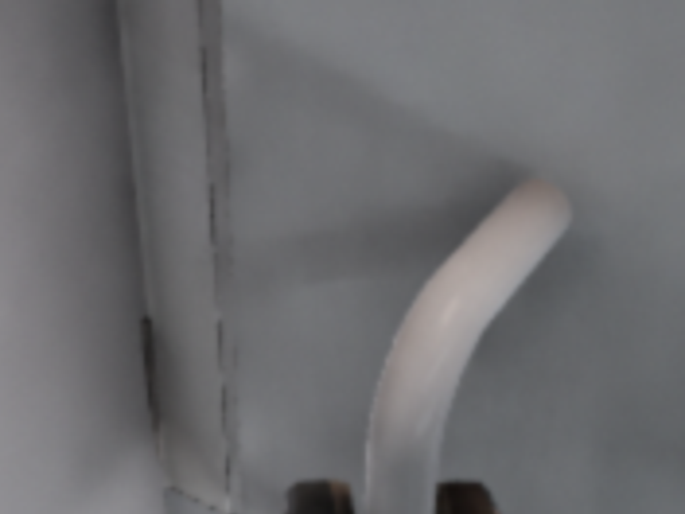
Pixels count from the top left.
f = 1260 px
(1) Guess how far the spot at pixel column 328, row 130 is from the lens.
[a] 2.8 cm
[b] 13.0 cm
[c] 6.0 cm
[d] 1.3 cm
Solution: [b]
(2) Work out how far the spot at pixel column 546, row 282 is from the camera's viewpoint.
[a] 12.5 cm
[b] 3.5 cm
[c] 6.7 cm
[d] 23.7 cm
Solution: [a]
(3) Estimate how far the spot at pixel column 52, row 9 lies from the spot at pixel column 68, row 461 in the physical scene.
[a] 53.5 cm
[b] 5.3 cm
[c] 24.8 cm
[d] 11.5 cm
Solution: [d]
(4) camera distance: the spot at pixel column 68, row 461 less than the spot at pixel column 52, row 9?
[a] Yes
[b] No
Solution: [b]
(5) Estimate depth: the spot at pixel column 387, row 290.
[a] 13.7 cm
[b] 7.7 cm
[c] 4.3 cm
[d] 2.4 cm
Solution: [a]
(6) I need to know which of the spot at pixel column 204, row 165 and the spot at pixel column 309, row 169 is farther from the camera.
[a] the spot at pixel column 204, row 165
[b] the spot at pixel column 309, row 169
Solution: [a]
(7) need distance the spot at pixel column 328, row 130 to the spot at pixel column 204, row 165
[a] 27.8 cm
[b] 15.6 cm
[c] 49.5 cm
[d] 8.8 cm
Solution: [b]
